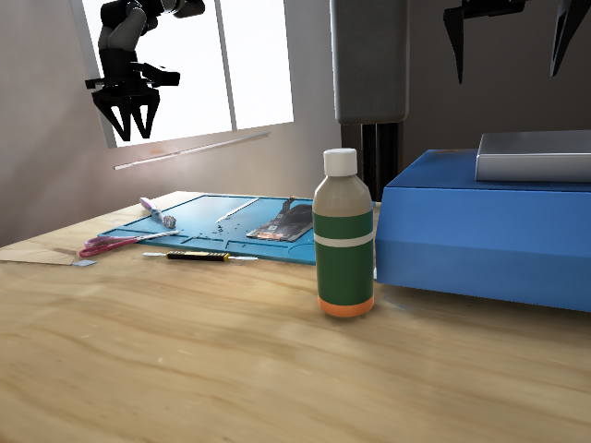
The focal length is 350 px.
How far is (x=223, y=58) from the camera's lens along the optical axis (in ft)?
4.584

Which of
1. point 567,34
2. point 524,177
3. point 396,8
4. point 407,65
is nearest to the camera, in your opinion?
point 524,177

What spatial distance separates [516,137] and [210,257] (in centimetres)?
36.5

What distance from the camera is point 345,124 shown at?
84.9cm

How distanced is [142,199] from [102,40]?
0.268 metres

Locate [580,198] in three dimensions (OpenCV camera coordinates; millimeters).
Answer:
(199, -16, 236)

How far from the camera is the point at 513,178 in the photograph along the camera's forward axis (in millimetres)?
274

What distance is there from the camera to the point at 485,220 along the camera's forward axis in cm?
25.6

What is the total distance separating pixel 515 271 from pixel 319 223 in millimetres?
147

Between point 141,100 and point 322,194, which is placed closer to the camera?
point 322,194

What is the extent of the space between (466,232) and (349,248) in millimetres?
91

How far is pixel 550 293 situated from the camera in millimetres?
242

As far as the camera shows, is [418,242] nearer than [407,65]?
Yes

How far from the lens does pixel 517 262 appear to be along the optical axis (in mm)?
243

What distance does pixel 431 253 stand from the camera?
0.269 m

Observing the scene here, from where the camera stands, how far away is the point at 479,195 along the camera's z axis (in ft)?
0.865

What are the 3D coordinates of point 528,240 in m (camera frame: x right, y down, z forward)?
(0.165, 0.013, 0.240)
